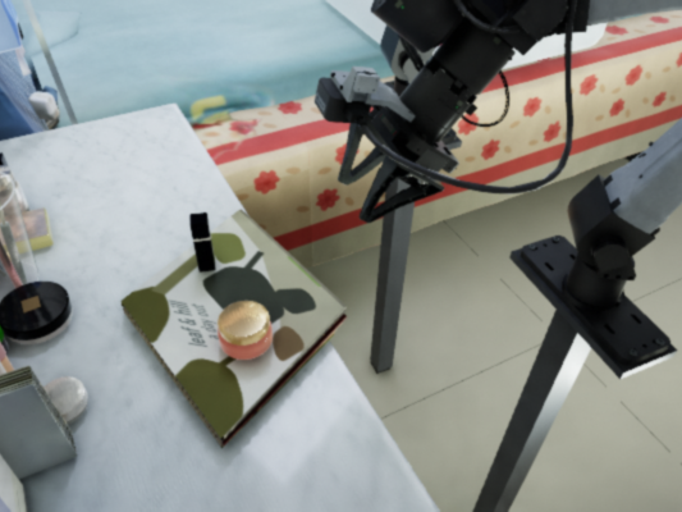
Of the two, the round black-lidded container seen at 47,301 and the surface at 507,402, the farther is the surface at 507,402.
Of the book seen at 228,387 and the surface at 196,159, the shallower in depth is the book seen at 228,387.
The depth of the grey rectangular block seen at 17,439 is 53.5 cm.
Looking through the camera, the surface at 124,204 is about 88.1 cm away.
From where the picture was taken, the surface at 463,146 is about 159.3 cm away.
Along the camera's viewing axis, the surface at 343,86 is 52.9 cm out.
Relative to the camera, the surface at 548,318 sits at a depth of 168.8 cm.
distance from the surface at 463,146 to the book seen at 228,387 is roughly 113.7 cm
